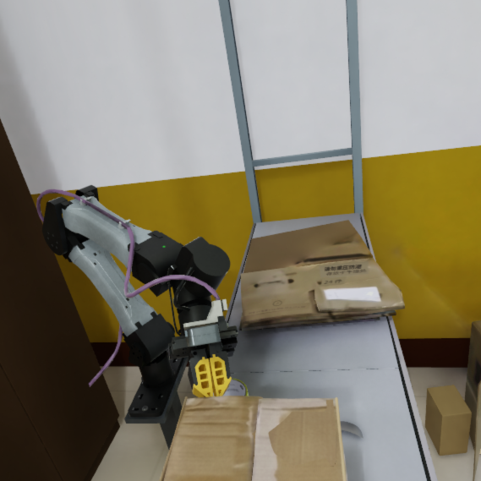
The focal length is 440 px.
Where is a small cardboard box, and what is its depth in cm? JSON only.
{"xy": [446, 418], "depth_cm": 148.4}
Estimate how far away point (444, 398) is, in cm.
154.5
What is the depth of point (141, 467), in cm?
174.8
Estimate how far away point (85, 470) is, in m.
1.664
